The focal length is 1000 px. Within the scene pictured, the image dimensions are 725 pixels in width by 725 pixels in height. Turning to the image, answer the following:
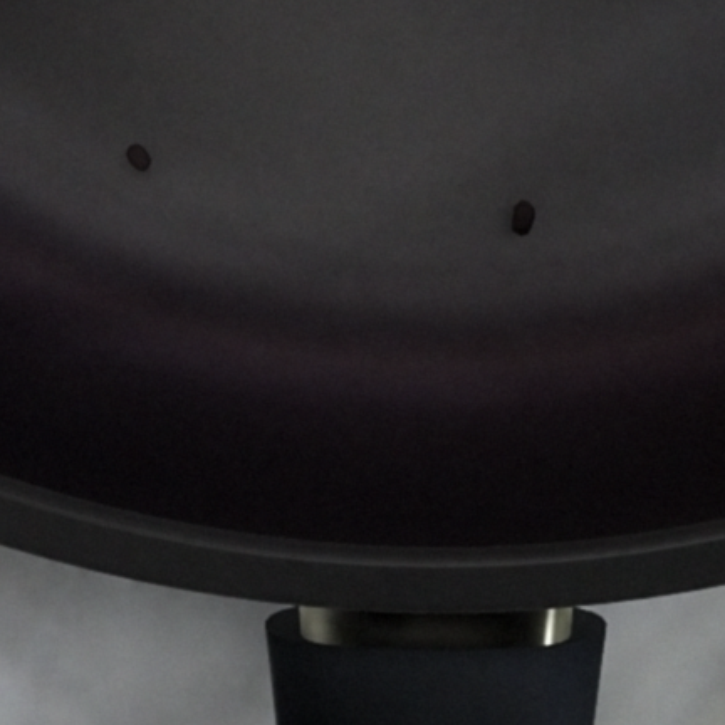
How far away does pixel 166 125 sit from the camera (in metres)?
0.160

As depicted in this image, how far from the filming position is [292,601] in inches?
4.54

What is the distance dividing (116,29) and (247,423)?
0.065m

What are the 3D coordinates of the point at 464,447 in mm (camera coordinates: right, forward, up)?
(14, 137, -12)

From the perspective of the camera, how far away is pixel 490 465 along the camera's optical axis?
132mm

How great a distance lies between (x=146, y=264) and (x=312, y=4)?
0.047m

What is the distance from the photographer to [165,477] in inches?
4.94

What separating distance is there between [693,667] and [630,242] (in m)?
0.087

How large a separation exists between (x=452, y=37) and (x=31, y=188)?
0.068m

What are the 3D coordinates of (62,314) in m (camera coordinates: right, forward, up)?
(-0.043, 0.150, 0.007)

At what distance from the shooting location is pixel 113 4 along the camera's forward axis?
0.514ft

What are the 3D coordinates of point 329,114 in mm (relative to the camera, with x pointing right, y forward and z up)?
(-5, 157, 38)

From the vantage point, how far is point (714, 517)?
4.42 inches

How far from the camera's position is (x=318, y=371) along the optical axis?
151mm

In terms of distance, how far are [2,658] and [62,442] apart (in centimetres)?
8.9

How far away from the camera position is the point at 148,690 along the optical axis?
196 mm

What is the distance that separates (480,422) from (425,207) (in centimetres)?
3.7

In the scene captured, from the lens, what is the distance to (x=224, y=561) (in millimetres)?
115
